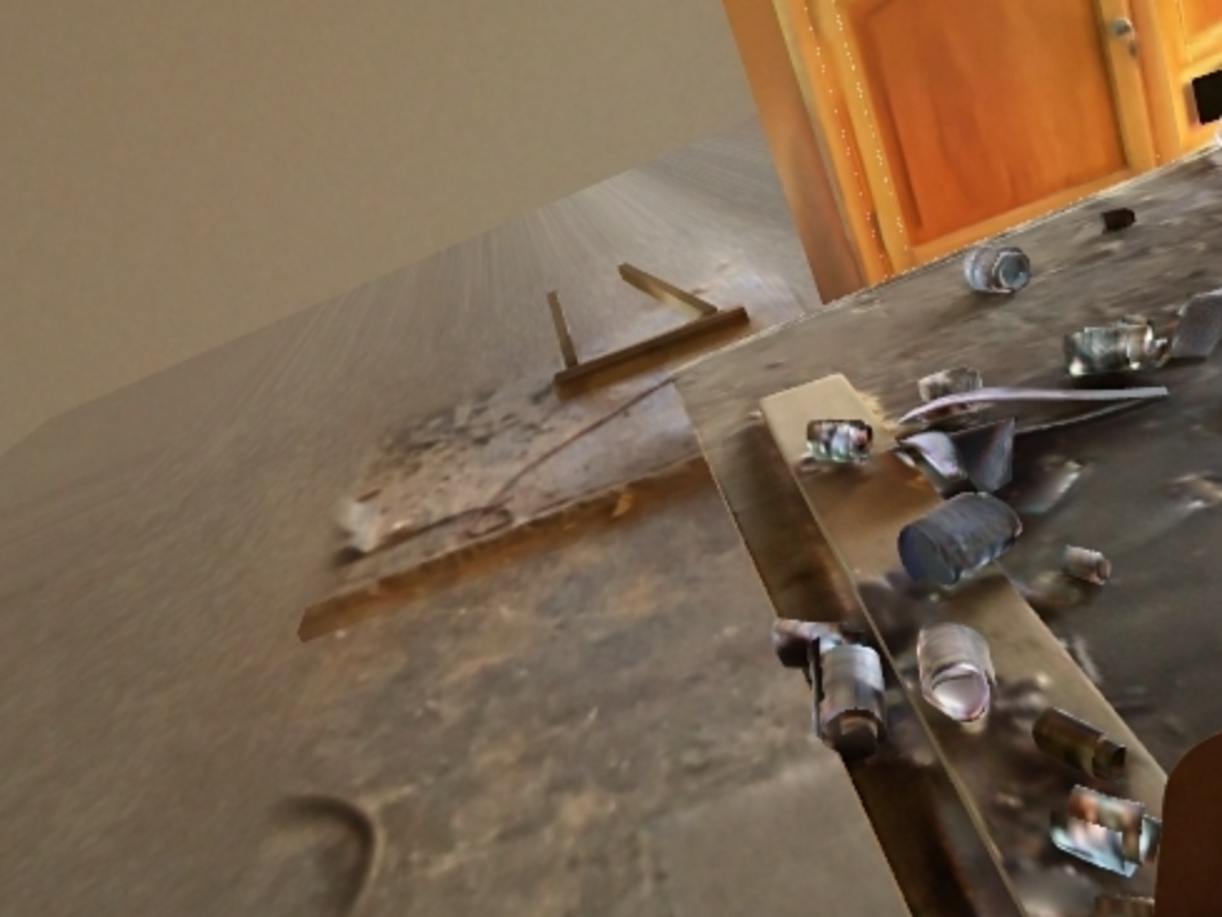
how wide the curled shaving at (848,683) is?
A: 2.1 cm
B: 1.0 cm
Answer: A
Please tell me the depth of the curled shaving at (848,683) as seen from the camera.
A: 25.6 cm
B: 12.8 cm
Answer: A
